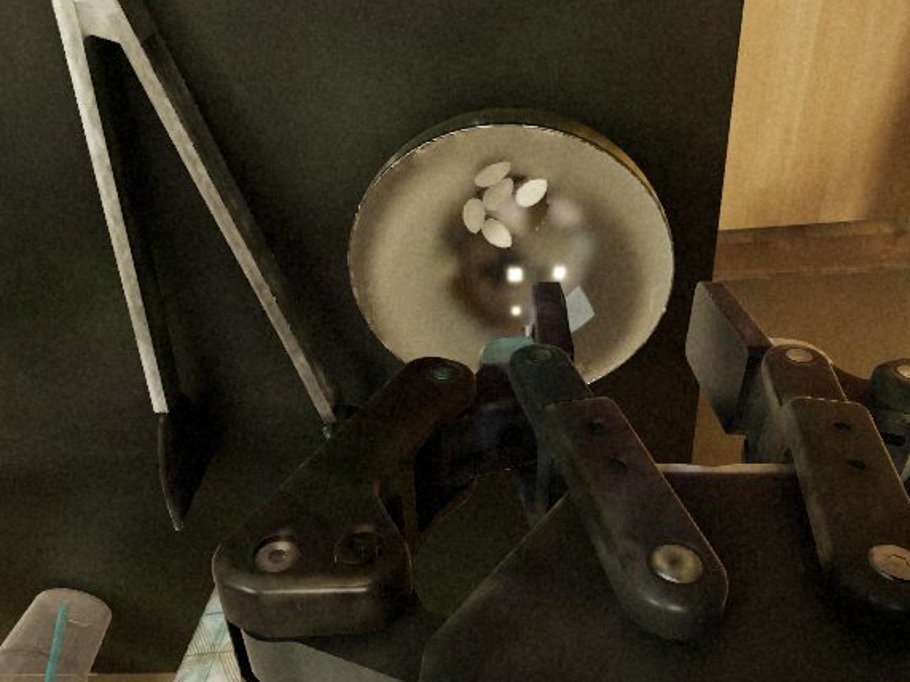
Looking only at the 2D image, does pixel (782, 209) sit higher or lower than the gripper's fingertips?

Higher.

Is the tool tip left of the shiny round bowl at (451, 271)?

No.

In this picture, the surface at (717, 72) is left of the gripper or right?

Right.

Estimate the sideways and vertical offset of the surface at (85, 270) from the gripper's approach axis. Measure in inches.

9.2 inches to the left; 1.9 inches down.

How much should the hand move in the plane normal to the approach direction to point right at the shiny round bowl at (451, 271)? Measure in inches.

2.1 inches to the left; 1.6 inches down.

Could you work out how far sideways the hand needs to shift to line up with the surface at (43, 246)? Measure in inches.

9.8 inches to the left.

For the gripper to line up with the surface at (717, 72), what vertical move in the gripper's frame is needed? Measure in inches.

1.7 inches up.

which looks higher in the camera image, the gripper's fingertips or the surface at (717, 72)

The surface at (717, 72).

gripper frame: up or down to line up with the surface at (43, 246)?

Down.

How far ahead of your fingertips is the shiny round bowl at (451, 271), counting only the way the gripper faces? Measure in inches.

Approximately 5.1 inches.

